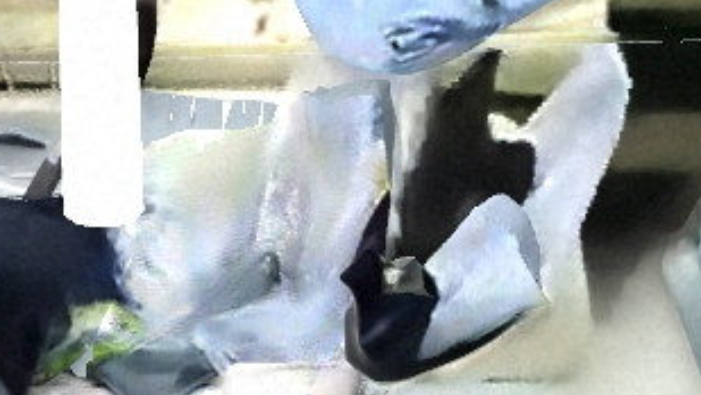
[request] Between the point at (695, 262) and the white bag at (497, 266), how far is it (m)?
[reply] 0.21 m
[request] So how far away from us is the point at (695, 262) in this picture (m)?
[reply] 3.31 m
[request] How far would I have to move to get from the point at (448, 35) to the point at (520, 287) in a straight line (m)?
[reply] 0.29 m
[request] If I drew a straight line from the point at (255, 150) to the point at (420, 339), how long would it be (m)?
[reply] 0.31 m
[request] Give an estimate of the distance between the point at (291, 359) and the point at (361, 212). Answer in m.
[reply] 0.17 m
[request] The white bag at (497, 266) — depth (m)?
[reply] 3.26 m
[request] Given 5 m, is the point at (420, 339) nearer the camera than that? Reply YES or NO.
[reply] YES
